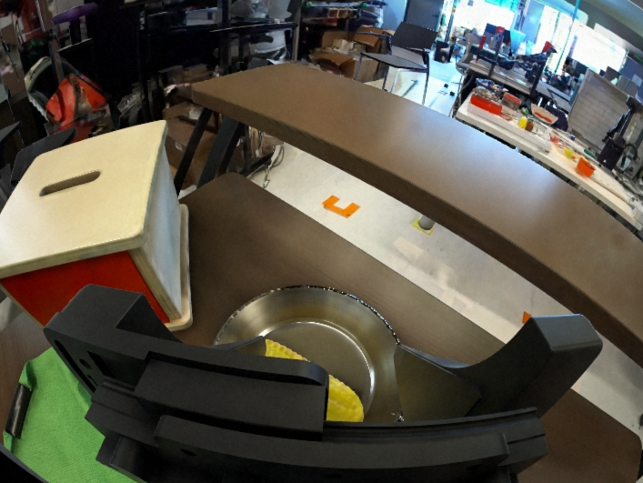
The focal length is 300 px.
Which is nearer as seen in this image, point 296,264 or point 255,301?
point 255,301

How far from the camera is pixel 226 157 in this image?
356 mm

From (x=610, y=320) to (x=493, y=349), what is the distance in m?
0.133

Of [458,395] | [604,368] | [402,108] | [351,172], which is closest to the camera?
[458,395]

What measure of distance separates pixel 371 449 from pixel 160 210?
8.84 inches

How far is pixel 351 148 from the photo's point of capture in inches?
6.97

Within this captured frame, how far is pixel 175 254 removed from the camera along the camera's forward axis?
0.772 feet

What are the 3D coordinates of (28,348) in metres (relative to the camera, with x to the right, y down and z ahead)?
(-0.277, 0.099, 0.170)

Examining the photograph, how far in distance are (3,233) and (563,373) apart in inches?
11.51

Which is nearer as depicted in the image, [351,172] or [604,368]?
[351,172]

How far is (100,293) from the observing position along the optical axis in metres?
0.052

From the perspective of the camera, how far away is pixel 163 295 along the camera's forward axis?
18.6 centimetres

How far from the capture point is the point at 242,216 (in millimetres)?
312

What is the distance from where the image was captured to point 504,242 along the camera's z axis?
0.449 ft

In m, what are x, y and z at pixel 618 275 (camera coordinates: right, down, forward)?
(0.200, 0.021, 0.128)

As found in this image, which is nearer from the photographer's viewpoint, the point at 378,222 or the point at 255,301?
the point at 255,301

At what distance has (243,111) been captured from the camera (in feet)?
0.707

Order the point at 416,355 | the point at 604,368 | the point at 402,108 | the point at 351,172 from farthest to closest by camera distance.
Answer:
the point at 604,368, the point at 402,108, the point at 351,172, the point at 416,355

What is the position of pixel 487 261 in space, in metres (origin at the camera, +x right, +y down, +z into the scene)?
(0.803, 0.094, 1.282)

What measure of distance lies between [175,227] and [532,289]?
1511 millimetres

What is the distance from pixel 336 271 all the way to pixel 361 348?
0.260 feet

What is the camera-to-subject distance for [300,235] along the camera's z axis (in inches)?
11.86

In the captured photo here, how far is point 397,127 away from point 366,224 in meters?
1.157
